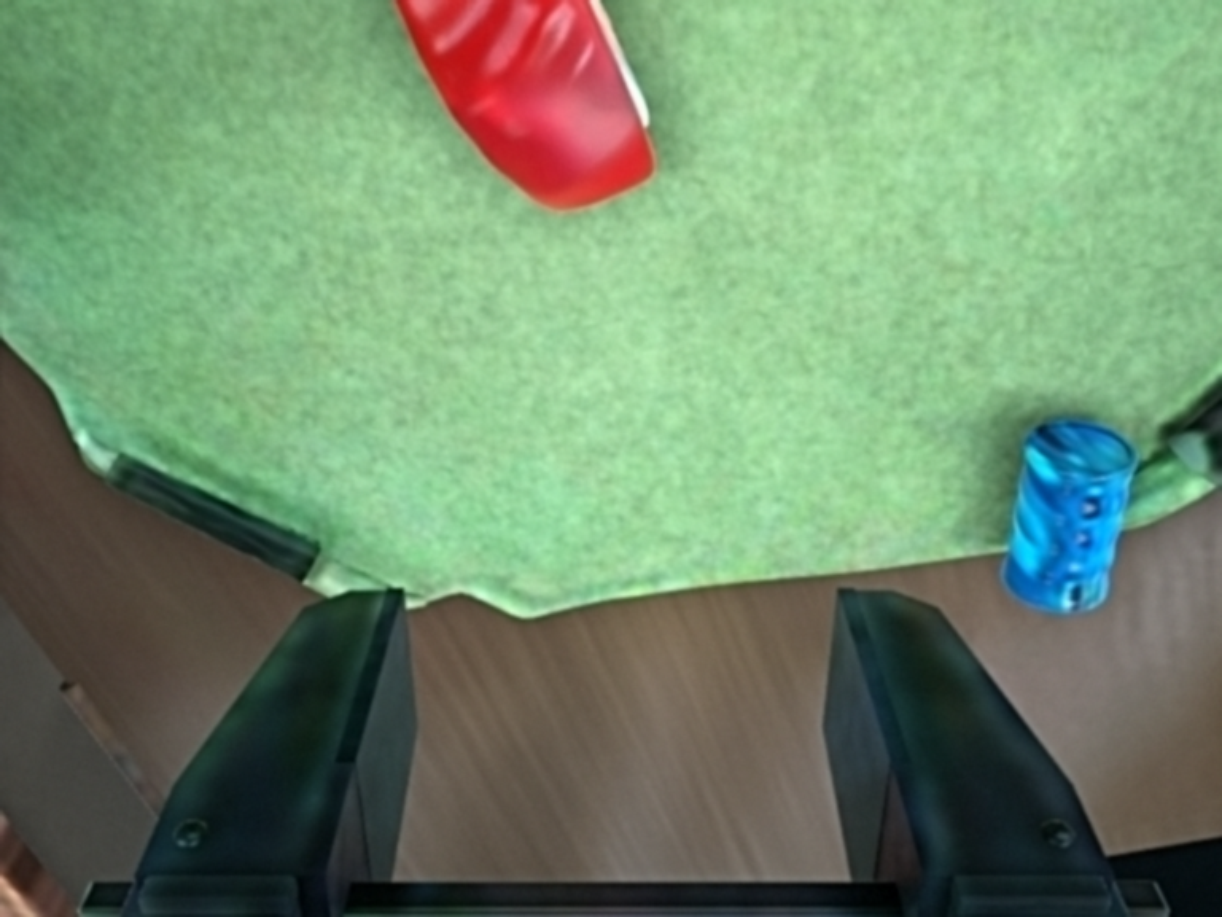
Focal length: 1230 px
The blue cylinder located at x=1081, y=500 — how wide is it in reality? [m] Answer in JSON.
=> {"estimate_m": 0.021}
What's the distance from my viewpoint to the blue cylinder located at x=1081, y=500? [m] Answer in JSON.
=> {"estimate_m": 0.249}
